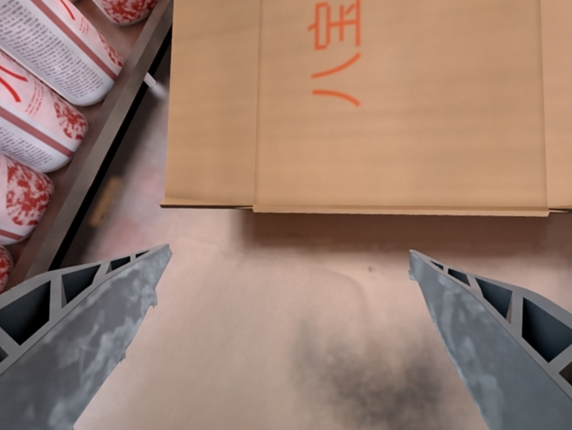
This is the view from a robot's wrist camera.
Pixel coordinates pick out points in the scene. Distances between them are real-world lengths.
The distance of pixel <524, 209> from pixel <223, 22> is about 192 mm.
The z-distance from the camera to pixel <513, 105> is 158 mm.
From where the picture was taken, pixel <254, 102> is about 198 mm away.
